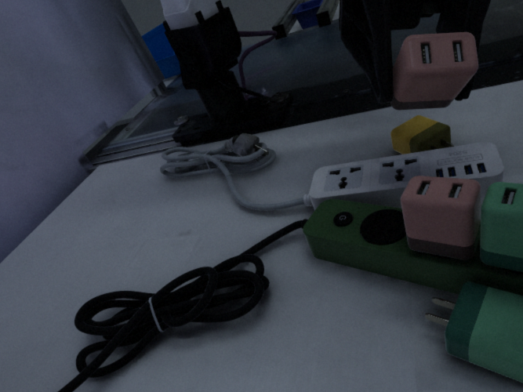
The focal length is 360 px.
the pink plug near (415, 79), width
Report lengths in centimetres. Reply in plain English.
The pink plug near (415, 79) is roughly 4.9 cm across.

